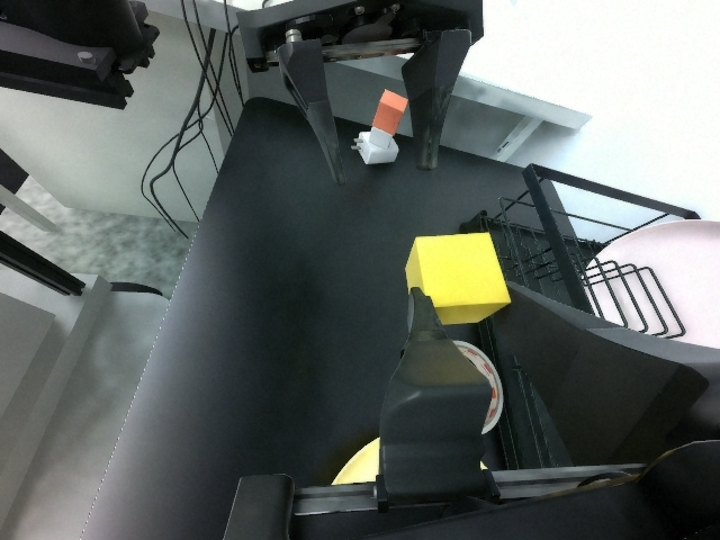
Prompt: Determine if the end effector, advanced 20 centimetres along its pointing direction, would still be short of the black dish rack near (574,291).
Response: no

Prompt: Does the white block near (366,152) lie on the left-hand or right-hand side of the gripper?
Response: left

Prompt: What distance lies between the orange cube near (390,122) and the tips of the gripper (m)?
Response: 0.320 metres

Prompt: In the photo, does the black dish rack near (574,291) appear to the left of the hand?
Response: no

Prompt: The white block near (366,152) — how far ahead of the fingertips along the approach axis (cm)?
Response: 33.9 centimetres

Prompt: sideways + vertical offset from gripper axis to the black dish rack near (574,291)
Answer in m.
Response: right 0.145 metres and down 0.053 metres

